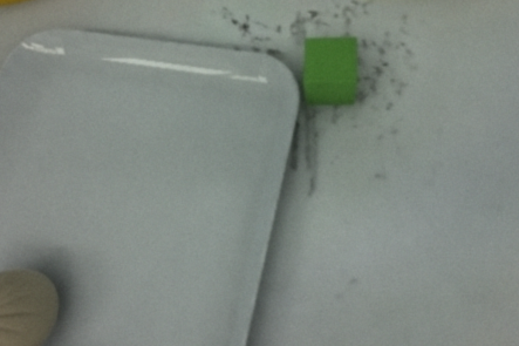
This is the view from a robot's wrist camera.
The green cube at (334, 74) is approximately 0.033 meters in width.
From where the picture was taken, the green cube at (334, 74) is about 0.234 meters away.
